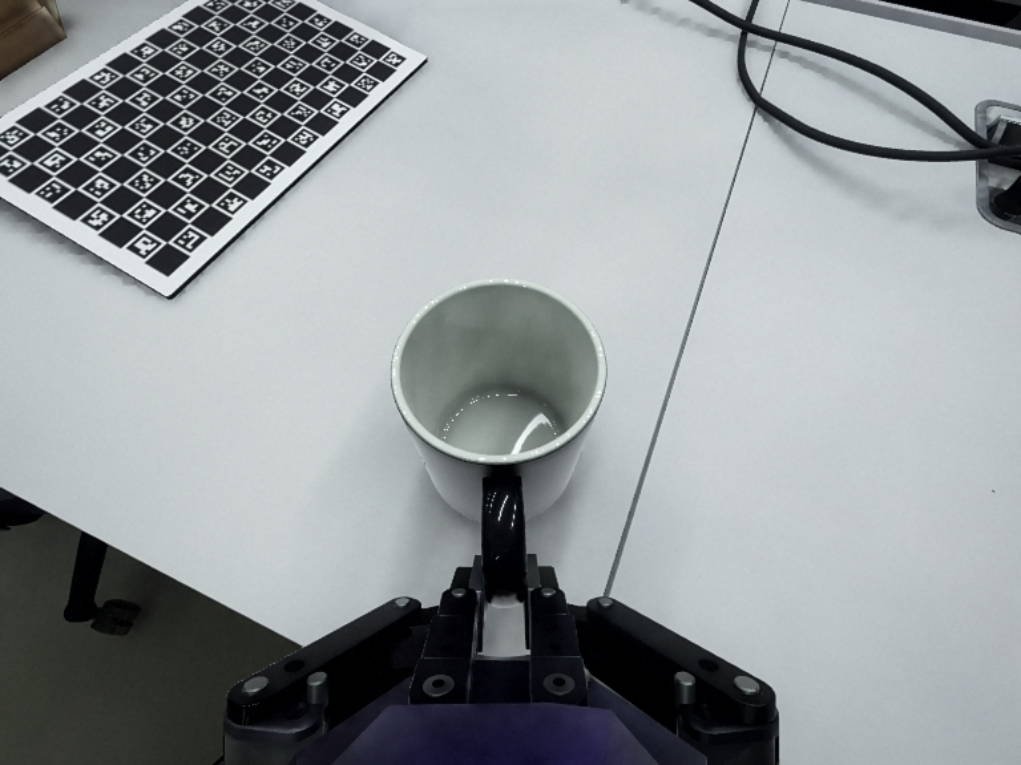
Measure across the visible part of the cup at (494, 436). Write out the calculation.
Real size ≈ 8.0 cm
Edges: (393, 397), (574, 467)
Size in the image = √((574 - 393)² + (467 - 397)²) = 194 px
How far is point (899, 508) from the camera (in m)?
0.25
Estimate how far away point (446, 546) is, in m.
0.24
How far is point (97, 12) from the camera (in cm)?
44.8
